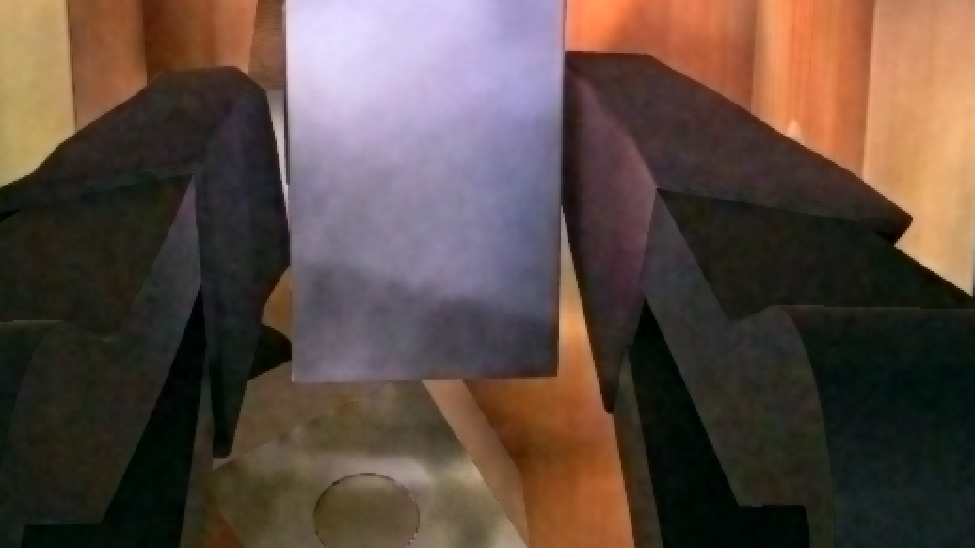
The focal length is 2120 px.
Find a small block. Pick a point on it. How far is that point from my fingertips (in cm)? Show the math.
Where the fingertips would meet: at (416, 106), depth ≈ 17.8 cm
Small block: at (445, 213), depth ≈ 16.5 cm
Ahead = object depth − fingertip depth = 16.5 − 17.8 = -1.3 cm
Right of the fingertips ≈ 0.2 cm
Down from the fingertips ≈ 0.8 cm
Total distance = √(ahead² + right² + down²) = √((-1.3)² + 0.2² + 0.8²) = 1.5 cm
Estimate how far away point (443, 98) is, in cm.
16.3
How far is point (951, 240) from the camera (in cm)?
24.8
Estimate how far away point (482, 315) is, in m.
0.168
